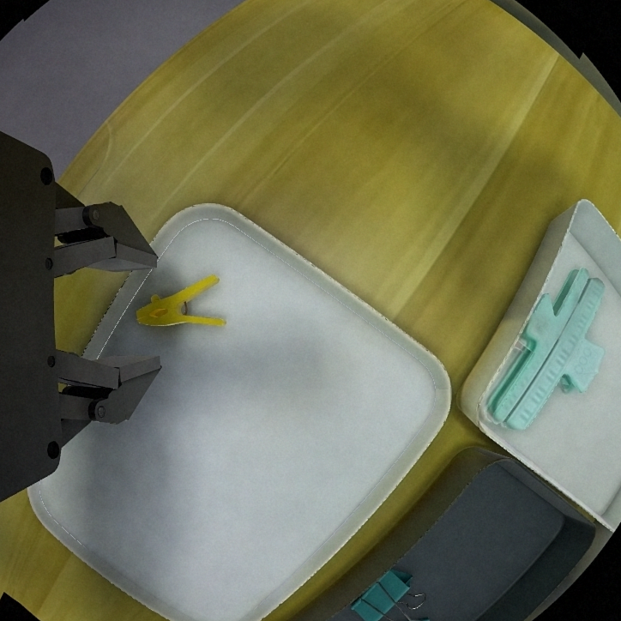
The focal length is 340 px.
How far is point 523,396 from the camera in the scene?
0.202 m

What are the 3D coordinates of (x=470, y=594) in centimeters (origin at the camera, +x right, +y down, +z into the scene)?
(14.5, 25.6, 20.1)

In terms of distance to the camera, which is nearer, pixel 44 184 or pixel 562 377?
pixel 44 184

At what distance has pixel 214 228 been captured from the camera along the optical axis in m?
0.207

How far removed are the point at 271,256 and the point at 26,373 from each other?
0.164 m

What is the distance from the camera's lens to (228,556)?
19.7cm

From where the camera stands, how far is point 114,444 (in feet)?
0.651

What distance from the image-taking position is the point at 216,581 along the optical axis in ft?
0.642

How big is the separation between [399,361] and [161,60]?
1426 millimetres

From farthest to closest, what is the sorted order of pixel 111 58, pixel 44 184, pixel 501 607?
pixel 111 58 → pixel 501 607 → pixel 44 184

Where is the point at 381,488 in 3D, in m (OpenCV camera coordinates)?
(0.047, 0.118, 0.198)

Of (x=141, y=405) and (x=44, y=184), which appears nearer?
(x=44, y=184)

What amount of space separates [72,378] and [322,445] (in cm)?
15.7

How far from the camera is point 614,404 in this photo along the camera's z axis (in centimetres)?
21.3

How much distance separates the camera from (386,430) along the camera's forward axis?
0.205 meters

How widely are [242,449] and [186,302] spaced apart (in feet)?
0.333

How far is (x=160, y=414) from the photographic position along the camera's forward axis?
0.201 meters
